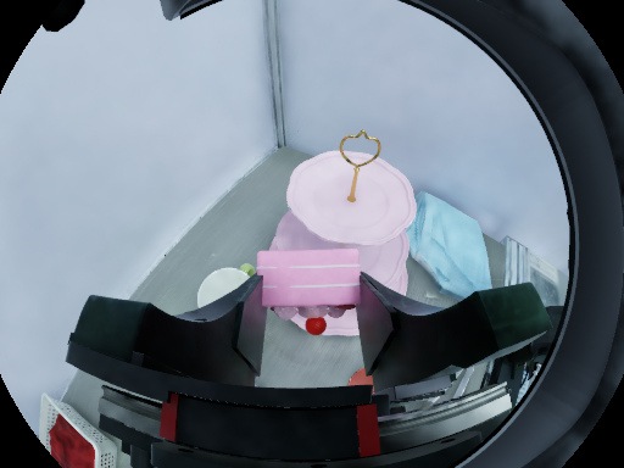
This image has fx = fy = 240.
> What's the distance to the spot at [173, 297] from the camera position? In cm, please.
40.4 cm
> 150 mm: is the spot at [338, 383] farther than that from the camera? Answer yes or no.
yes
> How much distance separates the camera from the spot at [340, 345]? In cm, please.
36.4 cm
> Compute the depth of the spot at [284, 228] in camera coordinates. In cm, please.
37.0 cm
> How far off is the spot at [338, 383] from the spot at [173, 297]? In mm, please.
348 mm
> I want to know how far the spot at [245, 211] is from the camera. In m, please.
0.530 m
